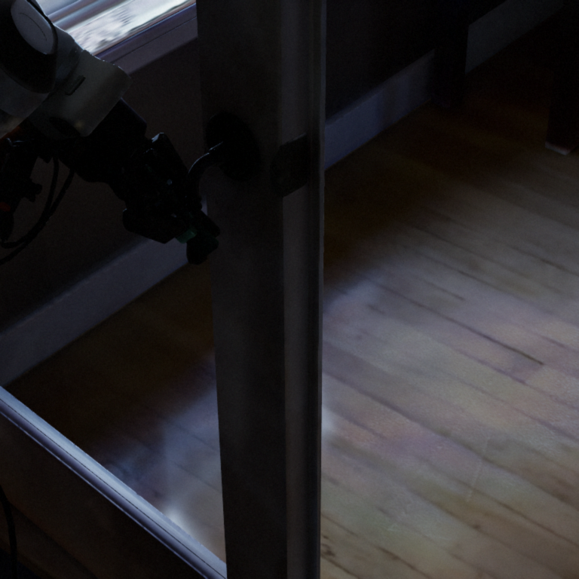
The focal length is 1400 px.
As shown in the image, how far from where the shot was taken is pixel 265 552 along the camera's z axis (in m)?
1.614

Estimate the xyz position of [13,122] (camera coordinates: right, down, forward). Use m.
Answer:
(-0.216, -0.131, 1.096)

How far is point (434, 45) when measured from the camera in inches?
117.28

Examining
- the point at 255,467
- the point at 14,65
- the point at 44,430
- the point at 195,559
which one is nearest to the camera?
the point at 14,65

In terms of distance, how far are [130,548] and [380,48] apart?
1.356 meters

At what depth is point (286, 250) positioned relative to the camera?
1.311 m

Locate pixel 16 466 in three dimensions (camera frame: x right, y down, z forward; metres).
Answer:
(-0.398, 0.258, 2.049)

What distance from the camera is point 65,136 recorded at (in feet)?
3.866

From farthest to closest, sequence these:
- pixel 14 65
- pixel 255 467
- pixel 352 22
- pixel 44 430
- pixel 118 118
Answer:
pixel 352 22
pixel 44 430
pixel 255 467
pixel 118 118
pixel 14 65

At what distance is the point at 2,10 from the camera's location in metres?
1.070

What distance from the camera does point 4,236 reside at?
3.856 ft

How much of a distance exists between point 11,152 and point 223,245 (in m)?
0.239

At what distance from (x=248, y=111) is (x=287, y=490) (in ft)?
1.518

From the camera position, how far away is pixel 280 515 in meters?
1.547

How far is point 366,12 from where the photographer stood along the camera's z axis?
2.778 m

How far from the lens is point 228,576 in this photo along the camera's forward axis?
171.3 cm

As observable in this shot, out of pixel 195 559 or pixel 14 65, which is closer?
pixel 14 65

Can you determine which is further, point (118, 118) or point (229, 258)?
point (229, 258)

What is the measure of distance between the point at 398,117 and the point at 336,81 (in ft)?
0.840

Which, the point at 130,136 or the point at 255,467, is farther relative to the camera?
the point at 255,467

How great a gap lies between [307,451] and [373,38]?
1.502 m

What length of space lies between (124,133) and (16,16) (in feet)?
0.546

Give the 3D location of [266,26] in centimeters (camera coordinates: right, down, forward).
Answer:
(-1.9, -22.0, 117.4)
